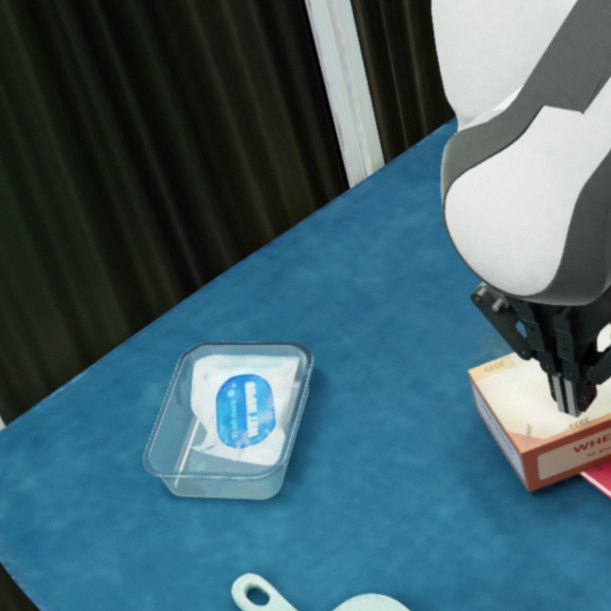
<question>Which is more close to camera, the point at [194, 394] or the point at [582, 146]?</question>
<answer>That would be the point at [582, 146].</answer>
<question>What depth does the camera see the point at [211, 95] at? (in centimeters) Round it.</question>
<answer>Around 125 cm.</answer>
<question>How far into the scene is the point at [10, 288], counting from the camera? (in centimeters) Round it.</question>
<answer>Maybe 118 cm.</answer>
